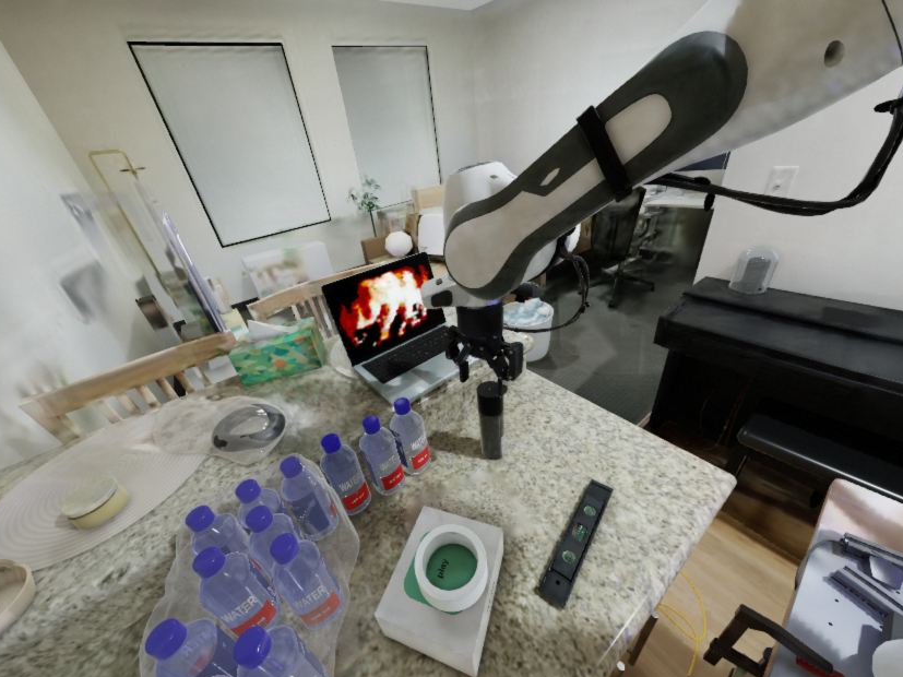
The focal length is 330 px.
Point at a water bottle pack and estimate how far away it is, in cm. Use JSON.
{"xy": [263, 617], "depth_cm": 34.8}
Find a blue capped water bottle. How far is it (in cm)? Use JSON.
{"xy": [413, 423], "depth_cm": 63.3}
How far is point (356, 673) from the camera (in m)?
0.440
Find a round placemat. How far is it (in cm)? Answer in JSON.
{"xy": [23, 523], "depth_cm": 56.7}
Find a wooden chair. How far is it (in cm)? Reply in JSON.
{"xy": [111, 382], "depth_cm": 76.9}
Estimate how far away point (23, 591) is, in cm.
44.0
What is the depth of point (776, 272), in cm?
131.1
